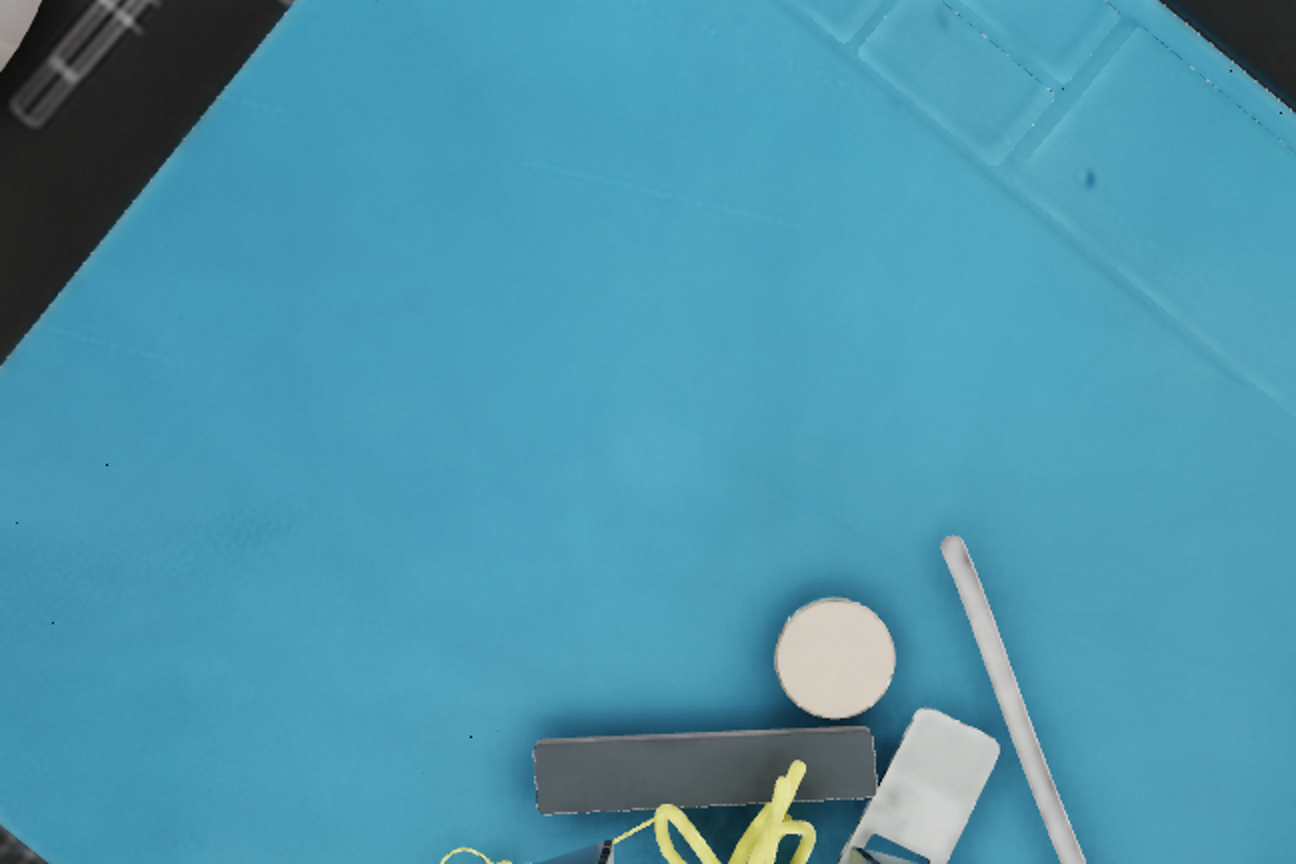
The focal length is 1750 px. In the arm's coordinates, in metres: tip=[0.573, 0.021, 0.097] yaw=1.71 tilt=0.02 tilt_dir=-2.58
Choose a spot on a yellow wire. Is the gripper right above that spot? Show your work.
Yellow wire: at (763, 839)
Spot straight below the gripper: (723, 810)
Gap right in the image ≈ 0.006 m
Gap up in the image ≈ -0.002 m
Image right, in the arm's axes = (cos(yaw), sin(yaw)) = (cos(1.71), sin(1.71)) = (-0.139, 0.990)
Image up, in the arm's axes = (-sin(yaw), cos(yaw)) = (-0.990, -0.139)
Move = gap right × image right + gap up × image up = 0.006 × (-0.139, 0.990) + (-0.002) × (-0.990, -0.139) = (0.001, 0.006) m
New position = tip + move = (0.573, 0.021) + (0.001, 0.006) = (0.574, 0.027) m
Length of the move = √(0.001² + 0.006²) = 0.006 m
Lined up (within 0.02 m)? 0.006 < 0.02, so yes
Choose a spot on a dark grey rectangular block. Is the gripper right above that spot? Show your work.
Dark grey rectangular block: at (611, 759)
Spot straight below the gripper: (723, 810)
Gap right in the image ≈ -0.016 m
Gap up in the image ≈ 0.008 m
Image right, in the arm's axes = (cos(yaw), sin(yaw)) = (cos(1.71), sin(1.71)) = (-0.139, 0.990)
Image up, in the arm's axes = (-sin(yaw), cos(yaw)) = (-0.990, -0.139)
Move = gap right × image right + gap up × image up = -0.016 × (-0.139, 0.990) + 0.008 × (-0.990, -0.139) = (-0.006, -0.017) m
New position = tip + move = (0.573, 0.021) + (-0.006, -0.017) = (0.567, 0.004) m
Length of the move = √((-0.006)² + (-0.017)²) = 0.018 m
Lined up (within 0.02 m)? 0.018 < 0.02, so yes
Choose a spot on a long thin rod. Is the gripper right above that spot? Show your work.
Long thin rod: at (965, 575)
Spot straight below the gripper: (723, 810)
Gap right in the image ≈ 0.034 m
Gap up in the image ≈ 0.036 m
Image right, in the arm's axes = (cos(yaw), sin(yaw)) = (cos(1.71), sin(1.71)) = (-0.139, 0.990)
Image up, in the arm's axes = (-sin(yaw), cos(yaw)) = (-0.990, -0.139)
Move = gap right × image right + gap up × image up = 0.034 × (-0.139, 0.990) + 0.036 × (-0.990, -0.139) = (-0.040, 0.029) m
New position = tip + move = (0.573, 0.021) + (-0.040, 0.029) = (0.533, 0.050) m
Length of the move = √((-0.040)² + 0.029²) = 0.049 m
Lined up (within 0.02 m)? 0.049 ≥ 0.02, so no
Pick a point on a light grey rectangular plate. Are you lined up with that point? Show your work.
Light grey rectangular plate: at (957, 757)
Spot straight below the gripper: (723, 810)
Gap right in the image ≈ 0.034 m
Gap up in the image ≈ 0.009 m
Image right, in the arm's axes = (cos(yaw), sin(yaw)) = (cos(1.71), sin(1.71)) = (-0.139, 0.990)
Image up, in the arm's axes = (-sin(yaw), cos(yaw)) = (-0.990, -0.139)
Move = gap right × image right + gap up × image up = 0.034 × (-0.139, 0.990) + 0.009 × (-0.990, -0.139) = (-0.014, 0.032) m
New position = tip + move = (0.573, 0.021) + (-0.014, 0.032) = (0.559, 0.053) m
Length of the move = √((-0.014)² + 0.032²) = 0.035 m
Lined up (within 0.02 m)? 0.035 ≥ 0.02, so no
